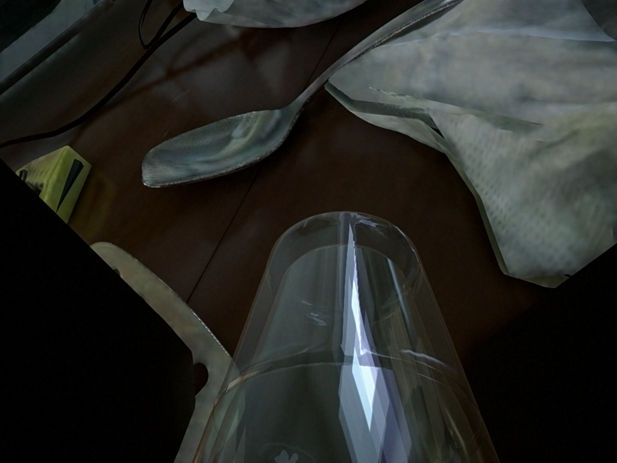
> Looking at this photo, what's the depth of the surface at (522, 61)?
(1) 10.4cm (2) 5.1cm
1
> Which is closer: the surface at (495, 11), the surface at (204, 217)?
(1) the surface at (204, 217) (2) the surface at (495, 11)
2
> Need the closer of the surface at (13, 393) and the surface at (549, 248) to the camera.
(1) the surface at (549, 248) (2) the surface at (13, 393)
2
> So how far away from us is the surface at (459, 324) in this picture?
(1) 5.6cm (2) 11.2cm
2
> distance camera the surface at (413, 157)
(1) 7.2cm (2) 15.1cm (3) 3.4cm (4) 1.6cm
2
